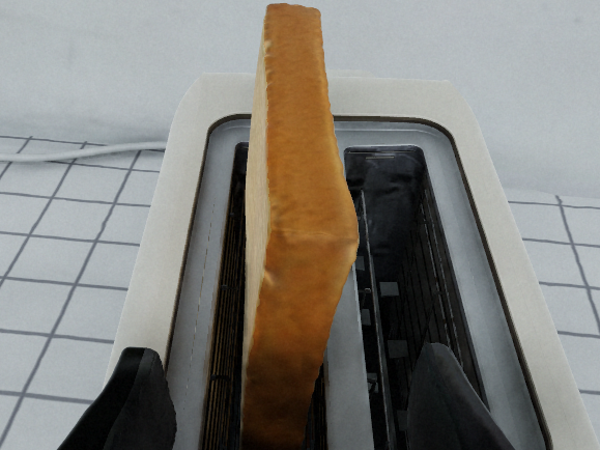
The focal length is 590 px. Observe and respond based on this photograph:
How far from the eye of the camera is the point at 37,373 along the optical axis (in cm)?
32.8

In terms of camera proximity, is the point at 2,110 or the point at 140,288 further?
the point at 2,110

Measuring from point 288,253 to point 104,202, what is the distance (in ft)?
1.158

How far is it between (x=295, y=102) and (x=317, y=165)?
0.027 metres

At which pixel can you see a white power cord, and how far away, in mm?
(84, 153), 458 mm

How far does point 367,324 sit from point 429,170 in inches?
2.64

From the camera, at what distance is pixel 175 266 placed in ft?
0.557

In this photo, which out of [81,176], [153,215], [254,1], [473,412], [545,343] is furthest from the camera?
[81,176]

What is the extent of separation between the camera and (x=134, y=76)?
44.4cm

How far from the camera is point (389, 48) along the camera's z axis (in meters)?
0.410

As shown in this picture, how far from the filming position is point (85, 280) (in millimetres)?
378

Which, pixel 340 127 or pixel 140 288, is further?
pixel 340 127

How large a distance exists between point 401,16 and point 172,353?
0.313 m

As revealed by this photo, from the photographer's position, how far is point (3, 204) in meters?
0.426

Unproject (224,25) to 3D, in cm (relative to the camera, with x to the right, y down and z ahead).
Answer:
(-5.3, -13.9, 40.9)

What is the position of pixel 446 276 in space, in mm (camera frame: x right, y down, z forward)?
(50, 17, 200)

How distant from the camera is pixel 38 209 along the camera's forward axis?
0.423 meters

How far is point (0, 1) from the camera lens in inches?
16.21
